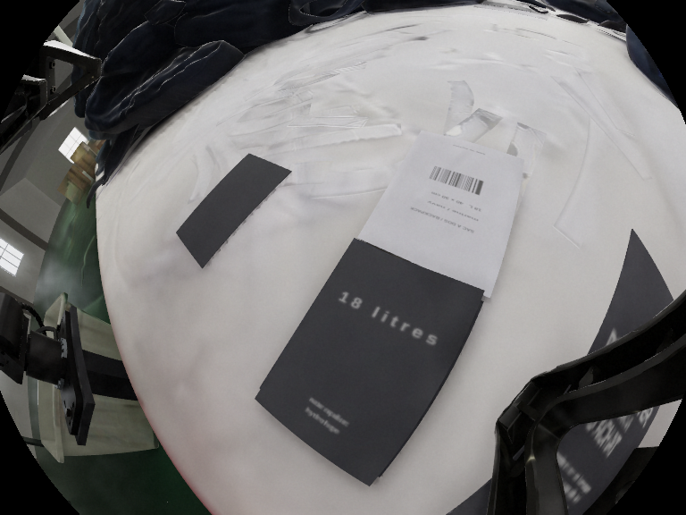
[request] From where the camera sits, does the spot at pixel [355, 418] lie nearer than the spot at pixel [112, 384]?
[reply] Yes.
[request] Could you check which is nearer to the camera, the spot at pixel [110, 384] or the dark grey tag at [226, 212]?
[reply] dark grey tag at [226, 212]
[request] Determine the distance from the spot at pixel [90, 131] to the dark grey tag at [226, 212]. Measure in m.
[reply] 1.128
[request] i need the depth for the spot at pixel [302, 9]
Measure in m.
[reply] 0.426
